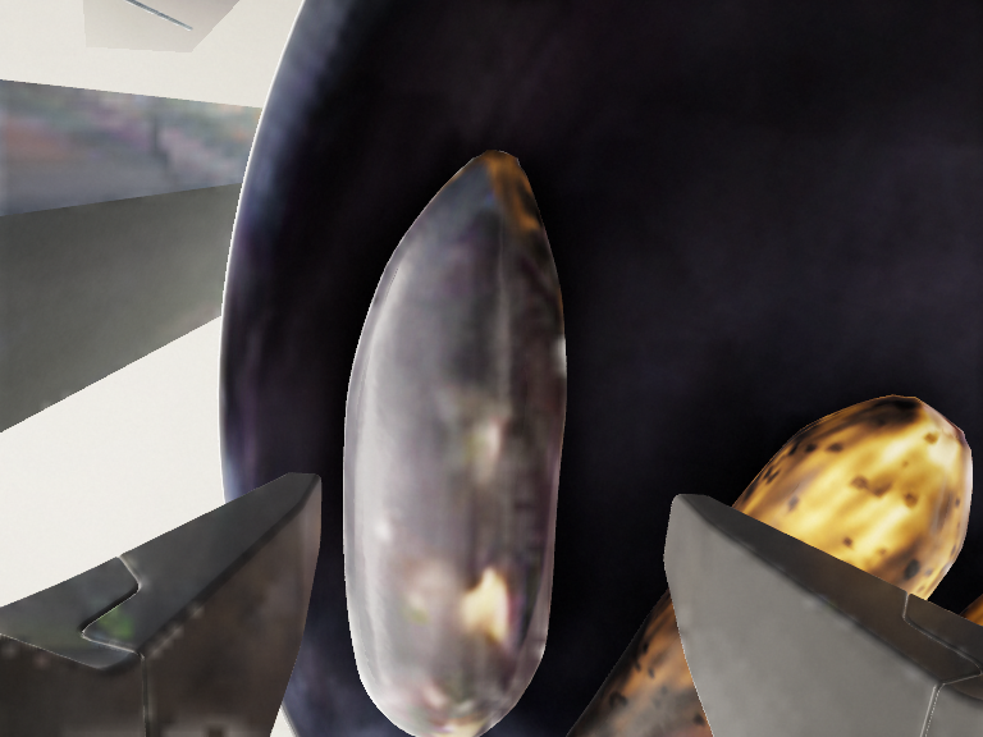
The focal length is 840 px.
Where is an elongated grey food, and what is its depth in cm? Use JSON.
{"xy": [483, 541], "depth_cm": 11.9}
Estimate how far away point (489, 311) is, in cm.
11.2
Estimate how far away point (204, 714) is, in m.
0.068
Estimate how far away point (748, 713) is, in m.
0.086
